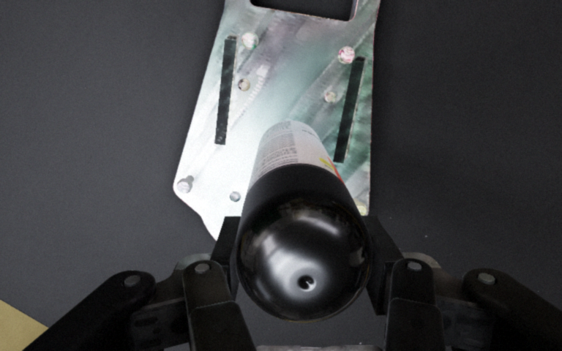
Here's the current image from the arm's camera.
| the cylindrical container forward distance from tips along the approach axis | 6.5 centimeters |
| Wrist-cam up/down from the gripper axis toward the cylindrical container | up |
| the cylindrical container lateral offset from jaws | right 0.4 centimeters |
